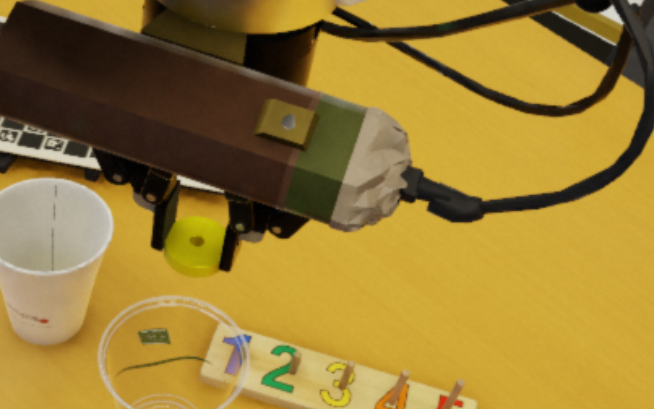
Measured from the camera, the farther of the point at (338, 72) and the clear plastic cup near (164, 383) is the point at (338, 72).
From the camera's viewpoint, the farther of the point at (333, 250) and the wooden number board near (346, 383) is the point at (333, 250).
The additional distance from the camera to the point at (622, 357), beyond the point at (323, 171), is 19.8 inches.
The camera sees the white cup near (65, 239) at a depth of 27.8 inches.
